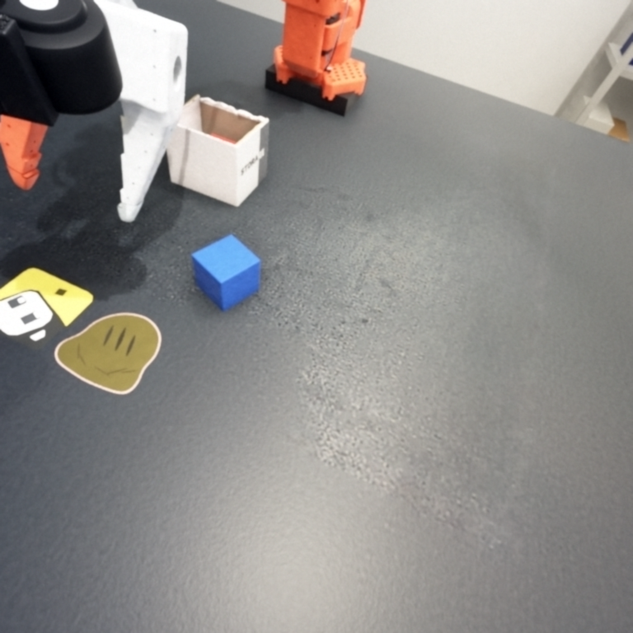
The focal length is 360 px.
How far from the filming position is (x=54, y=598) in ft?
0.453

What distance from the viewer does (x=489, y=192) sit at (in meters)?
0.362

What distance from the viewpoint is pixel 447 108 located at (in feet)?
1.523

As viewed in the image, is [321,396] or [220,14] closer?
[321,396]

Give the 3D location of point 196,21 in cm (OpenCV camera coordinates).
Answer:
(-16.7, -41.0, 49.4)

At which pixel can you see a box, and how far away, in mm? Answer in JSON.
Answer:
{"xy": [192, 145], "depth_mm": 259}

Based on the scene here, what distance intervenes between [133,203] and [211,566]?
0.186 metres

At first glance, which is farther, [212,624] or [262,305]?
[262,305]

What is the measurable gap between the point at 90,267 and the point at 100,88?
0.505 feet

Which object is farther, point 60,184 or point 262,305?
point 60,184

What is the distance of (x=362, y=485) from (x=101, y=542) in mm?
118

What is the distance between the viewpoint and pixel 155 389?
0.191 metres

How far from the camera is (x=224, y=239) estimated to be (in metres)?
0.223

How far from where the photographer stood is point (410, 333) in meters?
0.241

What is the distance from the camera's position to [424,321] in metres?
0.249

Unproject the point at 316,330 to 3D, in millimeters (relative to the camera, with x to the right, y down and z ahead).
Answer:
(0, 9, 230)

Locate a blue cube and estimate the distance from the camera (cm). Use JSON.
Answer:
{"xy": [224, 274], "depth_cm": 20.7}

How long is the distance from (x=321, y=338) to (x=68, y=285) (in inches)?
6.27

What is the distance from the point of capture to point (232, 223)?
27.4 centimetres
